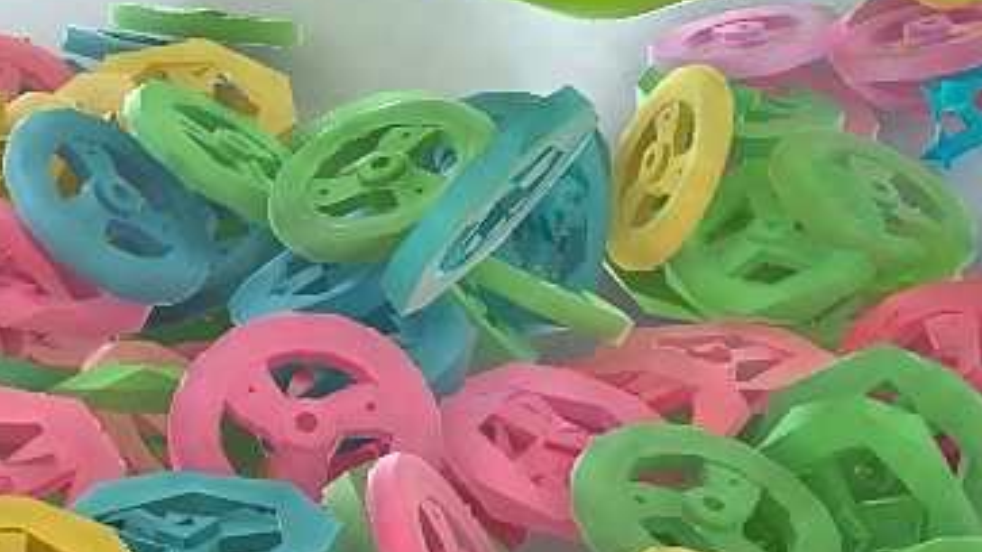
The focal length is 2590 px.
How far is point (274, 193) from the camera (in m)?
0.323
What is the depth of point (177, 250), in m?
0.323
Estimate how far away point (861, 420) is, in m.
0.286
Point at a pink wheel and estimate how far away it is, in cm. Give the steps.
Position in the image: (307, 442)
Opposite edges: (185, 373), (443, 442)
Apparent size = sqrt((443 - 185)^2 + (442 - 373)^2) = 267 px
True size ≈ 3.0 cm
Depth = focal length * true size / apparent size = 2590 * 3.0 / 267 = 29.1 cm
